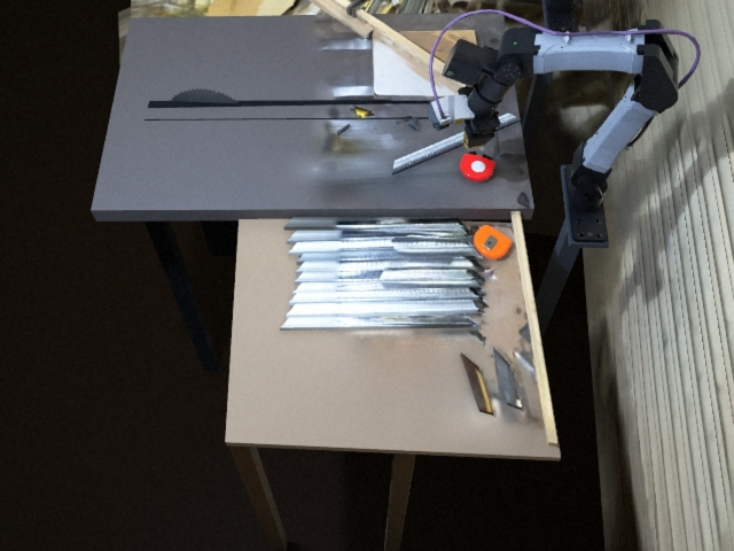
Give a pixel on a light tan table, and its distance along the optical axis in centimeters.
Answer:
(345, 371), 154.2 centimeters

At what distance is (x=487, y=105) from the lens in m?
1.481

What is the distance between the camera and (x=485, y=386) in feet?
5.010

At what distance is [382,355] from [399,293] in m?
0.137

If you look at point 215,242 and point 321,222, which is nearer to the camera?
point 321,222

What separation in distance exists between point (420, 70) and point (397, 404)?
83.8 centimetres

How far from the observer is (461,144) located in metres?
1.792

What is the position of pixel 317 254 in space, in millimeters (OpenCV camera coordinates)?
(-105, -45, 1668)

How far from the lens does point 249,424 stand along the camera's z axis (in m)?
1.484

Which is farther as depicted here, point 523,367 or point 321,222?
point 321,222

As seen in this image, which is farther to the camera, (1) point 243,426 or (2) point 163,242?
(2) point 163,242

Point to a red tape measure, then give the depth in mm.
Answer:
(468, 165), 1744 mm

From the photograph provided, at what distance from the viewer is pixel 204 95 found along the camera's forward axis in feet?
6.056

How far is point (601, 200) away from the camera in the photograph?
1650 mm

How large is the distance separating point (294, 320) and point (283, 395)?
15.6 cm

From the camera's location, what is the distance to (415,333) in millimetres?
1586

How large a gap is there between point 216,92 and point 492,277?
76.7 centimetres

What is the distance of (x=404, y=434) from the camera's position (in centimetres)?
147.5

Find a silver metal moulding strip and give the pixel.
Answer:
[416,160]

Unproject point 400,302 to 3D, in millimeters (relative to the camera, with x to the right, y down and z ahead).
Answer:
(68, 54, 1603)
